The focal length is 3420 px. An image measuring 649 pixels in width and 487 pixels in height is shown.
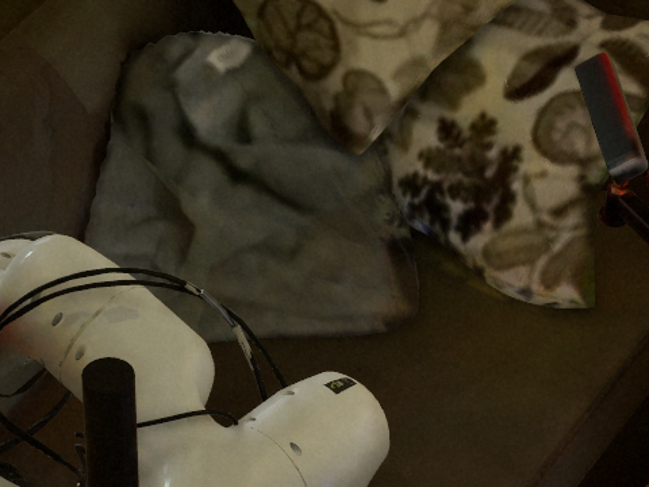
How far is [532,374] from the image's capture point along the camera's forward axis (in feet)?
13.13

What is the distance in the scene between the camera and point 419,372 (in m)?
4.00

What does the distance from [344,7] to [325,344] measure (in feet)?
1.35

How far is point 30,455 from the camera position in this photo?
154.21 inches

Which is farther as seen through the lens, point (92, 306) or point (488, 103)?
point (488, 103)

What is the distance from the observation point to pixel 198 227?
4072 mm

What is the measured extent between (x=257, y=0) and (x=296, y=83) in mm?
112

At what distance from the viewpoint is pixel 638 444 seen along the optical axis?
168.46 inches

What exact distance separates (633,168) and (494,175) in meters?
0.86

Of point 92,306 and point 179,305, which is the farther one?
point 179,305

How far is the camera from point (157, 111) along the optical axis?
411.6cm

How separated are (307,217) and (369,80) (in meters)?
0.18

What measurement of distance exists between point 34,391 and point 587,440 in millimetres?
648

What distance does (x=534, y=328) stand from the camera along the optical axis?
406.3 centimetres

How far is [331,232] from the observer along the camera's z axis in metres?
4.11

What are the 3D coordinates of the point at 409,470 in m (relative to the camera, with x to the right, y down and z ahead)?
(0.096, 0.257, 3.880)

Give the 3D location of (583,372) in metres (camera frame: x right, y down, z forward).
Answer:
(0.304, 0.152, 4.014)

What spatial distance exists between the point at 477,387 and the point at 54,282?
119.8cm

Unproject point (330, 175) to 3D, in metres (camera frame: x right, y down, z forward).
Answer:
(0.007, -0.083, 4.164)

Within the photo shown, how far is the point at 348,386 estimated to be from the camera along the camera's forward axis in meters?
2.92

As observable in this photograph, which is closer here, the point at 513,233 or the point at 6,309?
the point at 6,309
